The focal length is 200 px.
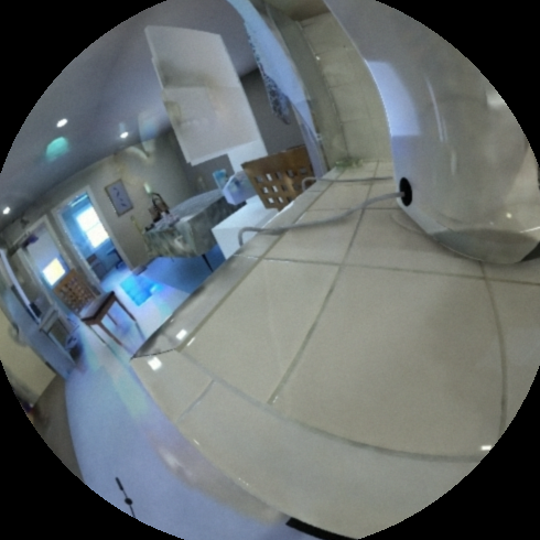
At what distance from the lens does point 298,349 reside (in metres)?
0.099

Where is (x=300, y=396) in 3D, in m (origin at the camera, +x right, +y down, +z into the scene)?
(0.014, 0.058, 0.077)

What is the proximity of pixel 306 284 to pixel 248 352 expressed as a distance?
62 millimetres

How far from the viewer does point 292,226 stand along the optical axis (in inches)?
8.56

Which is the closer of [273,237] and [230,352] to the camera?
[230,352]

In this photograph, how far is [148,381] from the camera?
10.2 centimetres

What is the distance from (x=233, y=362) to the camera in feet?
0.342

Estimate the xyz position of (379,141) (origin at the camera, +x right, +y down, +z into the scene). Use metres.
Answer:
(0.290, -0.338, 0.387)

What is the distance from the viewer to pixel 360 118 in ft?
1.217

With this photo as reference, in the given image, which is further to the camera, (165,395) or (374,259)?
(374,259)

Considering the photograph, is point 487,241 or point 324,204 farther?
point 324,204

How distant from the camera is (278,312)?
0.126m

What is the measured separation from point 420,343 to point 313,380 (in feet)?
0.186

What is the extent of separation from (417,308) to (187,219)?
1.541 metres

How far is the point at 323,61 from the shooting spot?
295mm

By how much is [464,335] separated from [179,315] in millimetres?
199

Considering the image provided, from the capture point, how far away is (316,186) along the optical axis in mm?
339
